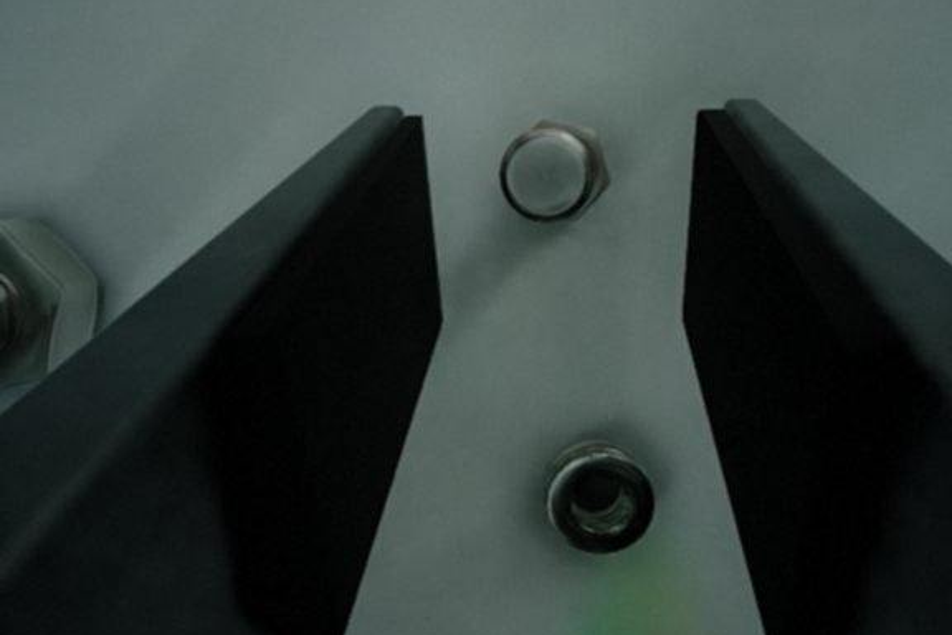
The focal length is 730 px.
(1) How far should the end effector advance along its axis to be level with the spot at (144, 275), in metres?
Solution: 0.04 m
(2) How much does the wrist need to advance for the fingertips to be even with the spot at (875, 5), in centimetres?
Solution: 5 cm
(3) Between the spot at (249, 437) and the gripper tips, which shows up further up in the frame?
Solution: The gripper tips
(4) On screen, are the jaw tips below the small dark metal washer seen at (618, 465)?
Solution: No
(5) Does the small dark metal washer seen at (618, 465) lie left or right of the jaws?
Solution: Right
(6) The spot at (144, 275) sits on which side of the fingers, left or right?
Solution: Left
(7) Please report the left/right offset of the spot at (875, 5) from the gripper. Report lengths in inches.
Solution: Right 2 in
